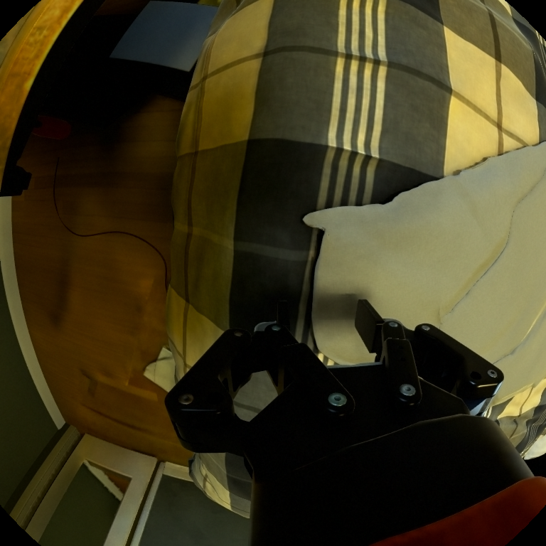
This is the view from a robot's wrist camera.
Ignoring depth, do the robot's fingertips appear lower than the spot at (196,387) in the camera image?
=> Nope.
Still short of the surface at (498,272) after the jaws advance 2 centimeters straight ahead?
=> Nope.
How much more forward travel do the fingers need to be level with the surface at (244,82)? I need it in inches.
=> Approx. 1.3 inches.
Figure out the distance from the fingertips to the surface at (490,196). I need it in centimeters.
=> Approx. 18.0 centimeters.
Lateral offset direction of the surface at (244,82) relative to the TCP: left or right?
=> Left.
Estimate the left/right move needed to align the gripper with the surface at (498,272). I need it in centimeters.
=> Right 18.0 centimeters.
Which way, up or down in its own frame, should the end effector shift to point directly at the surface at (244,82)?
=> Up.
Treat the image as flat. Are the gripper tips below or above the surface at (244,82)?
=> Below.
